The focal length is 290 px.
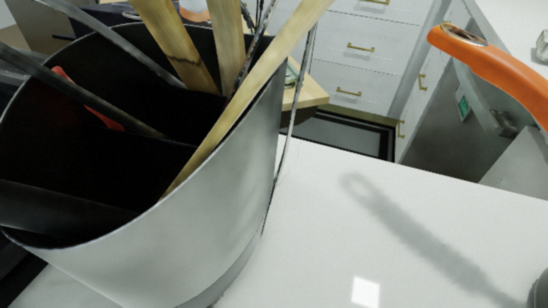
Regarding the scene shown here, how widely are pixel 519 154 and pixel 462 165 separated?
235mm

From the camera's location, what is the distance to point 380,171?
0.323 metres

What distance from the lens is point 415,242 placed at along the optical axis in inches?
10.22

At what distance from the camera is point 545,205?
30.1 centimetres

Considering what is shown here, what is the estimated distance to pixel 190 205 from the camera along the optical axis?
11.6 cm

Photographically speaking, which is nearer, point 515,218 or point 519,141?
point 515,218

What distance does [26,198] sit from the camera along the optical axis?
94 mm

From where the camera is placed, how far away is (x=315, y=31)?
161.5 cm

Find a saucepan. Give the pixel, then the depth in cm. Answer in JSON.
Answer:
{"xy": [533, 97], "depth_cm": 19.7}

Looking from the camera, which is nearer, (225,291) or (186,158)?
(186,158)

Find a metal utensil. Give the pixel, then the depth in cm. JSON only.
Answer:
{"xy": [160, 71], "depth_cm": 19.8}

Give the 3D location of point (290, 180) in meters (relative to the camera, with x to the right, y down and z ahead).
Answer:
(0.018, 0.029, 0.305)

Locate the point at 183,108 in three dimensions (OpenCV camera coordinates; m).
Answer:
(-0.069, -0.035, 0.218)

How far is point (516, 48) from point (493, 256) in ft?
1.947

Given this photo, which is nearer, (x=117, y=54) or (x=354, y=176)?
(x=117, y=54)

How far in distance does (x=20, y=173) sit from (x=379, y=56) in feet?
5.562

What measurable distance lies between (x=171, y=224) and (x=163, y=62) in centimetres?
16.0

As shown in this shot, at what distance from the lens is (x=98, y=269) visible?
0.110m

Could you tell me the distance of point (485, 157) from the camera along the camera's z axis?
25.29 inches
